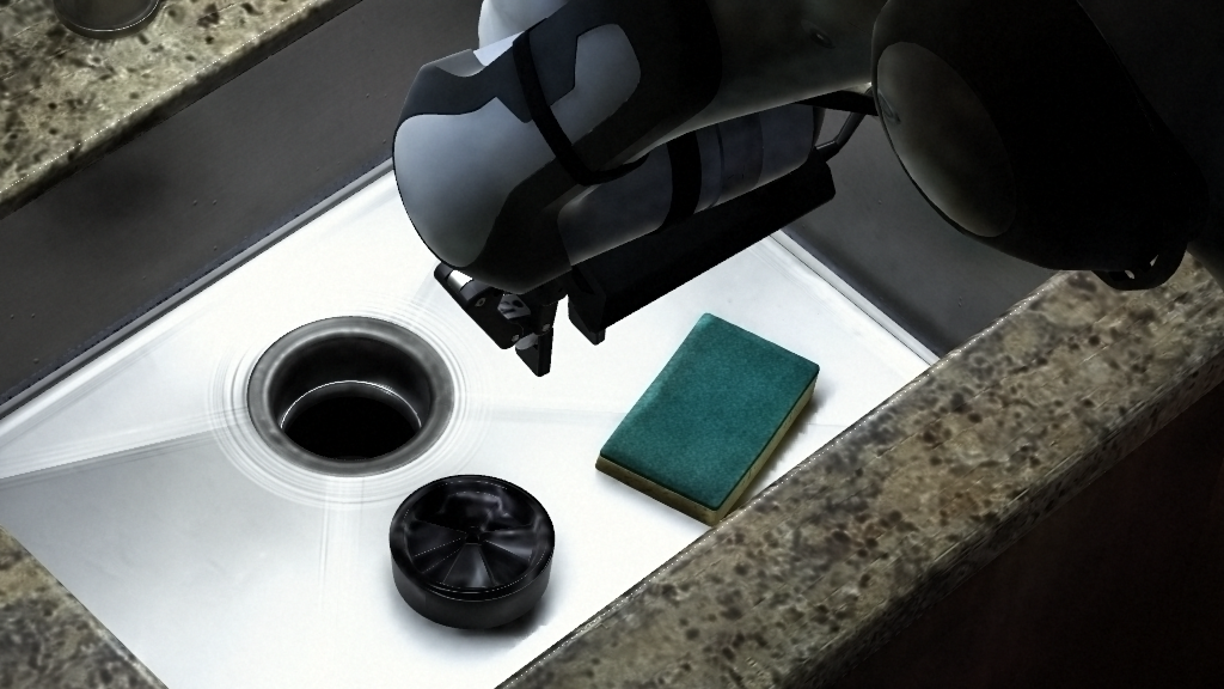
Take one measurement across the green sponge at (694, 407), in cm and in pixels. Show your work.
True size ~ 7.8 cm
Edges: (654, 379), (767, 459)
Size in pixels = sqrt((767 - 654)**2 + (459 - 379)**2) = 138 px
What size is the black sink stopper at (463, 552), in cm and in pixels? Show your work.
True size ~ 8.5 cm
Edges: (391, 552), (553, 552)
Size in pixels = 553 - 391 = 162 px
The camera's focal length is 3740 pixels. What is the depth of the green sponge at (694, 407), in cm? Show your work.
Depth = focal length * true size / size in pixels = 3740 * 7.8 / 138 = 211.4 cm
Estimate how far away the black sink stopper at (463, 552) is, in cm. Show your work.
Depth = focal length * true size / size in pixels = 3740 * 8.5 / 162 = 196.2 cm
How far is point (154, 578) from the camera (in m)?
1.968
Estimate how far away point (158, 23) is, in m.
2.005
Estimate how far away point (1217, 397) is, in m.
2.031
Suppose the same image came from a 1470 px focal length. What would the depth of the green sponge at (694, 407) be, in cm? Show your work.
Depth = focal length * true size / size in pixels = 1470 * 7.8 / 138 = 83.1 cm
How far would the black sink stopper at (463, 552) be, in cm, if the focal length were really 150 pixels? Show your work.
Depth = focal length * true size / size in pixels = 150 * 8.5 / 162 = 7.9 cm
